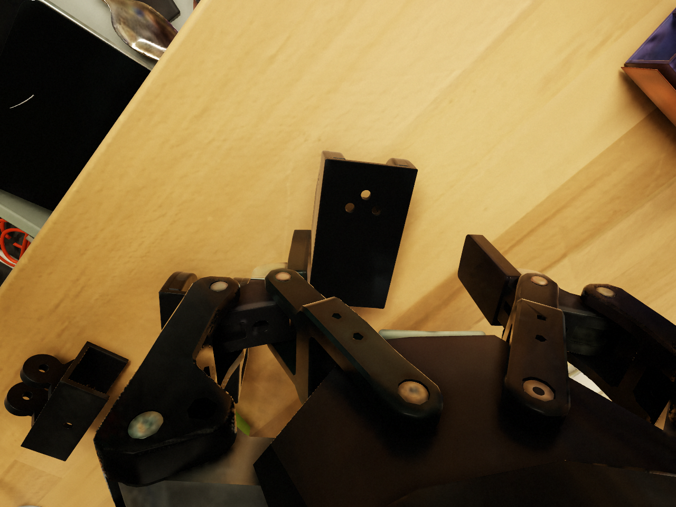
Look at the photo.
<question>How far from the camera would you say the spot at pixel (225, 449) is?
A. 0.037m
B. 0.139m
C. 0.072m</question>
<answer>C</answer>
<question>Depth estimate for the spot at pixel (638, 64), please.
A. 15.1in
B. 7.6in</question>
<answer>B</answer>
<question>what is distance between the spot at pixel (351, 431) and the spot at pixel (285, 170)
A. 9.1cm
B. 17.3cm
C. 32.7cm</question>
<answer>B</answer>
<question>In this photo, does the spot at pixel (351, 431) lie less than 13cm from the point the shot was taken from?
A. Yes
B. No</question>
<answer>A</answer>
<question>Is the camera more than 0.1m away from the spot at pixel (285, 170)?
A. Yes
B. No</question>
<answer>A</answer>
